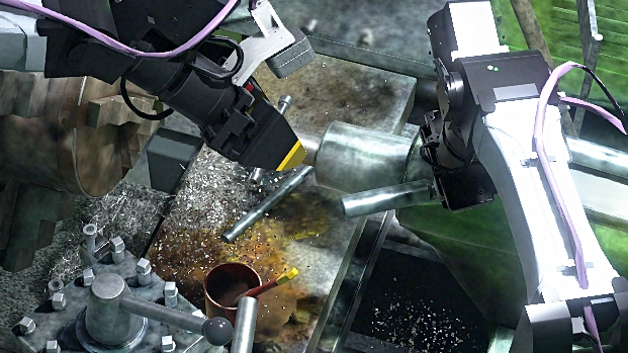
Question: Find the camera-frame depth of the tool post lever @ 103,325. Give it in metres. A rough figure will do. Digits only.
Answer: 1.2

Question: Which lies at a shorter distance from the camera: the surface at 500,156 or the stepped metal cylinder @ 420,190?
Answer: surface at 500,156

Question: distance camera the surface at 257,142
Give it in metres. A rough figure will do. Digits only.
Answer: 1.2

